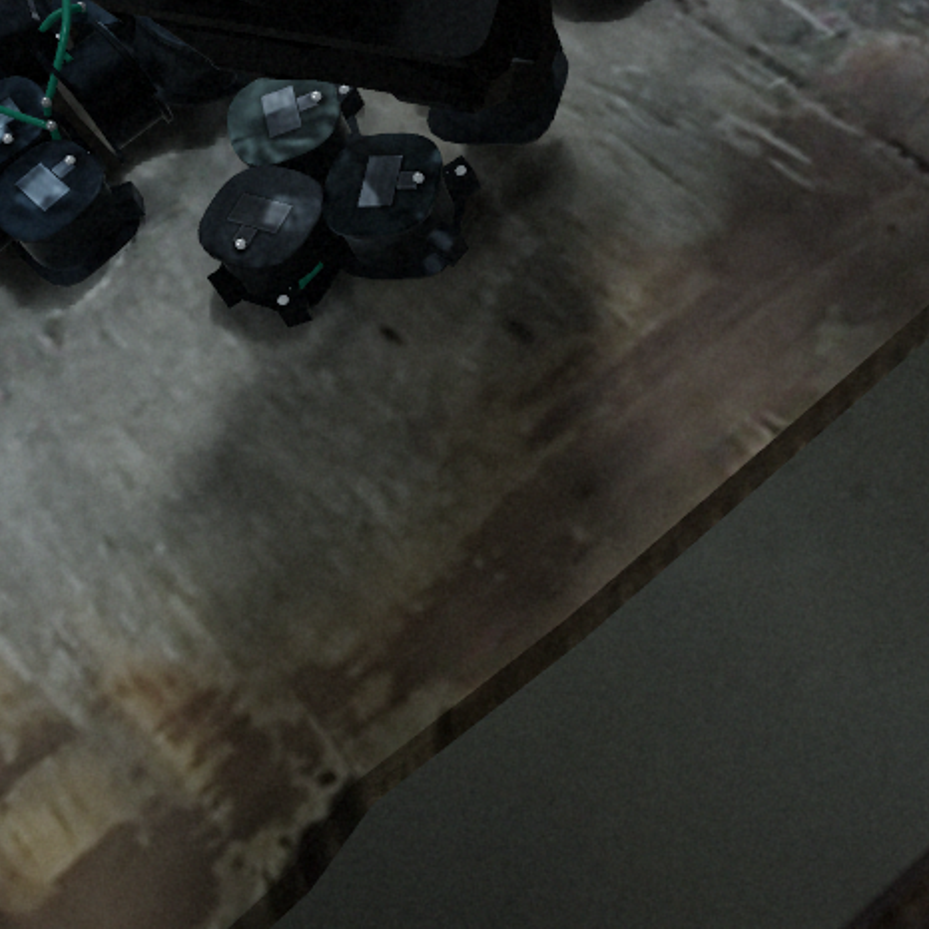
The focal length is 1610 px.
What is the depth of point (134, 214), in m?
0.472
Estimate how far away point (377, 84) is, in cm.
34.7
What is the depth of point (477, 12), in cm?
31.2
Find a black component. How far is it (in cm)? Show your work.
Pixel: (296, 256)
Edge pixels: (201, 220), (340, 263)
Apparent span = sqrt((340 - 201)**2 + (263 - 220)**2) = 145 px
True span ~ 3.9 cm
Depth = focal length * true span / apparent span = 1610 * 3.9 / 145 = 43.3 cm
